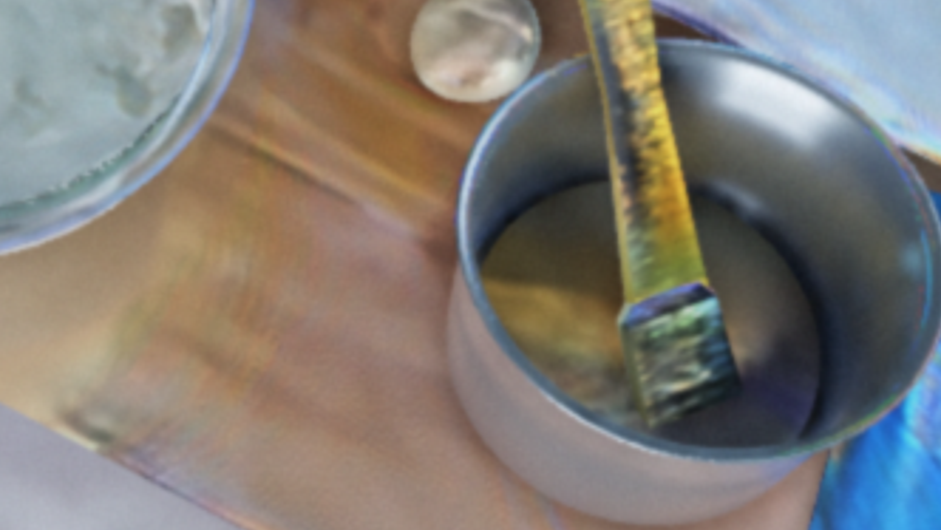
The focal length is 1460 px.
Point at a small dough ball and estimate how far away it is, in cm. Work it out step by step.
Position in the image: (460, 43)
Endpoints: (411, 38), (541, 38)
Size in the image = 541 − 411 = 130 px
True size ≈ 4.7 cm
Depth = focal length × true size / size in the image = 1460 × 4.7 / 130 = 52.8 cm
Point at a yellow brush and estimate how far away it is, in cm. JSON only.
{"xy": [653, 202], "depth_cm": 44.2}
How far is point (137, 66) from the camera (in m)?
0.491
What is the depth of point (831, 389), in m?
0.459
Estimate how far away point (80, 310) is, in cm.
48.5
